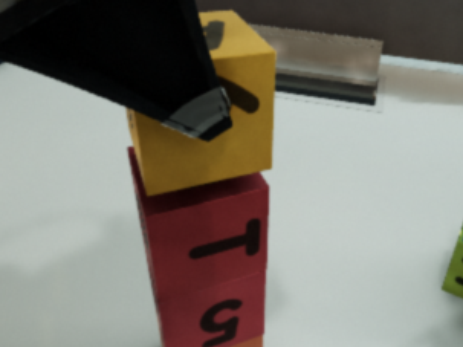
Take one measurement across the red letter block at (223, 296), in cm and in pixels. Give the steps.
Real span ≈ 5.2 cm
Edge pixels: (155, 309), (265, 289)
Span in pixels = √((265 - 155)² + (309 - 289)²) = 112 px
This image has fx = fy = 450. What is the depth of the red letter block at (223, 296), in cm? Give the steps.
Depth = focal length × real span / span in pixels = 450 × 5.2 / 112 = 20.9 cm
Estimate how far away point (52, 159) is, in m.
0.441
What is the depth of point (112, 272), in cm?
32.9
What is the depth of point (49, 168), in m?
0.428
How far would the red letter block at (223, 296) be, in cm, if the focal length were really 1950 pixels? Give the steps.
Depth = focal length × real span / span in pixels = 1950 × 5.2 / 112 = 90.5 cm
